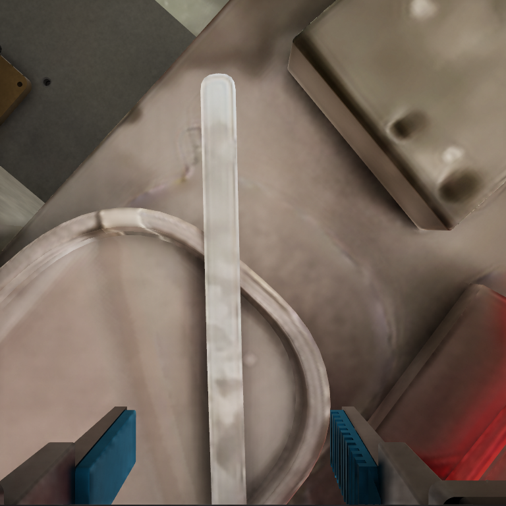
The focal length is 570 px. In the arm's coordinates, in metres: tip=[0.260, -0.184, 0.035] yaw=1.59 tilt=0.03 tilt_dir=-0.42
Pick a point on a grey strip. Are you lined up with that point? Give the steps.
Grey strip: pixel (224, 194)
Going straight down, the gripper lands at: (239, 399)
Error right in the image ~ -0.005 m
Error up in the image ~ 0.075 m
Image right, in the arm's axes = (cos(yaw), sin(yaw)) = (cos(1.59), sin(1.59)) = (-0.019, 1.000)
Image up, in the arm's axes = (-sin(yaw), cos(yaw)) = (-1.000, -0.019)
Move = error right * image right + error up * image up = -0.005 * (-0.019, 1.000) + 0.075 * (-1.000, -0.019) = (-0.075, -0.006) m
Target = tip + move = (0.260, -0.184) + (-0.075, -0.006) = (0.185, -0.190) m
Distance to move = sqrt((-0.075)**2 + (-0.006)**2) = 0.075 m
Lined up (within 0.02 m)? 0.075 >= 0.02, so no
